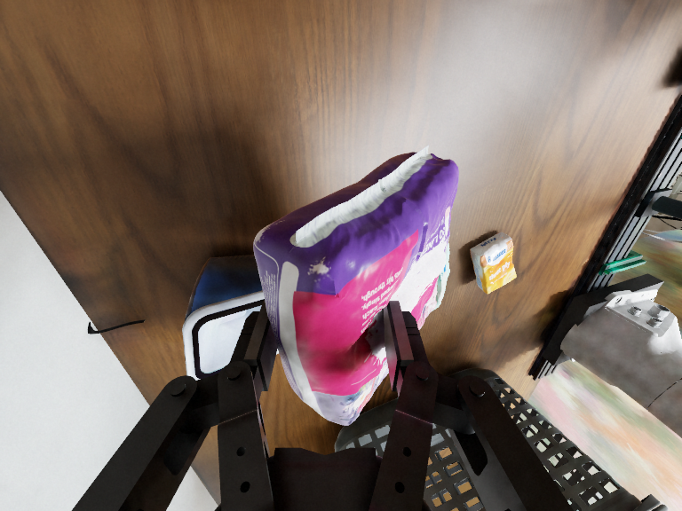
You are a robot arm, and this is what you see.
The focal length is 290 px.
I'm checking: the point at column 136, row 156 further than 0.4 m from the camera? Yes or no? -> no
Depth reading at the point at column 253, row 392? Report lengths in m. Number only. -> 0.102
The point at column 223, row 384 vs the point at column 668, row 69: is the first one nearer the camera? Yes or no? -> yes
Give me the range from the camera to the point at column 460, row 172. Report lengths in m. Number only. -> 0.333
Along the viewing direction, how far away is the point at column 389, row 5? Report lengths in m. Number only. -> 0.227
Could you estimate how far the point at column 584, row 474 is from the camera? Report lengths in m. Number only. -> 0.405
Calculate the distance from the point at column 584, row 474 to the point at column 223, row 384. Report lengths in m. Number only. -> 0.552
